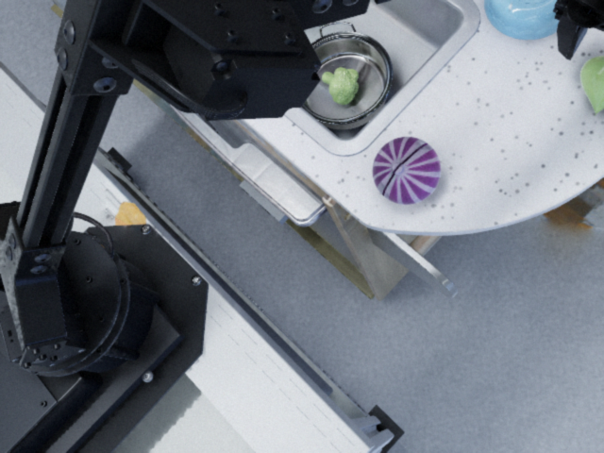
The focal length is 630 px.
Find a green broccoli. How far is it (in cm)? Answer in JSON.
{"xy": [343, 89], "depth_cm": 61.6}
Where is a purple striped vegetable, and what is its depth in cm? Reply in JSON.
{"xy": [407, 159], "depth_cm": 49.7}
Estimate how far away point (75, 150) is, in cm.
29.5
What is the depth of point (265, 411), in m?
0.476
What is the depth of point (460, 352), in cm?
102.4
